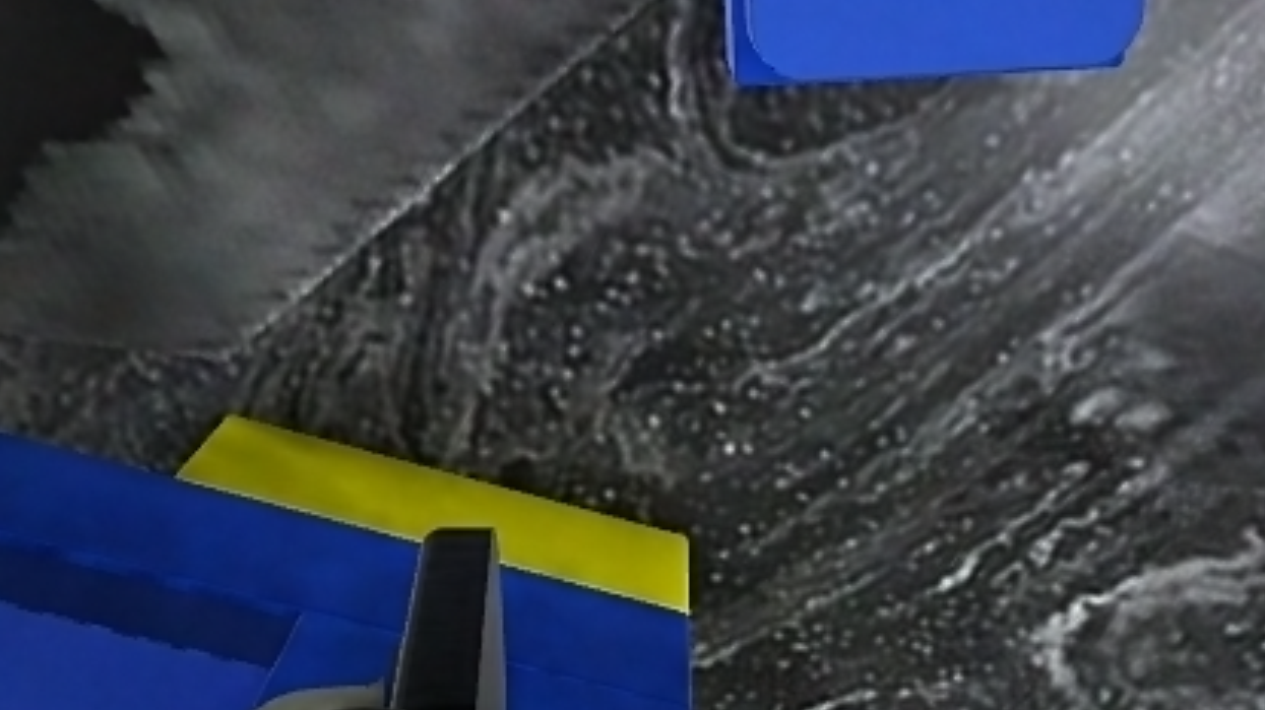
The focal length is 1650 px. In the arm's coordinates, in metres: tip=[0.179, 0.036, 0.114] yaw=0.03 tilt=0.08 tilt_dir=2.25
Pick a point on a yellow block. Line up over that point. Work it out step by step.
Yellow block: pixel (400, 504)
Spot straight below the gripper: (808, 270)
Error right in the image ≈ -0.075 m
Error up in the image ≈ -0.040 m
Image right, in the arm's axes = (cos(yaw), sin(yaw)) = (cos(0.03), sin(0.03)) = (1.000, 0.030)
Image up, in the arm's axes = (-sin(yaw), cos(yaw)) = (-0.030, 1.000)
Move = error right · image right + error up · image up = -0.075 · (1.000, 0.030) + (-0.040) · (-0.030, 1.000) = (-0.074, -0.042) m
Goal = tip + move = (0.179, 0.036) + (-0.074, -0.042) = (0.105, -0.006) m
Distance to move = √((-0.074)² + (-0.042)²) = 0.085 m
Lined up to begin with (within 0.02 m)? 0.085 ≥ 0.02, so no
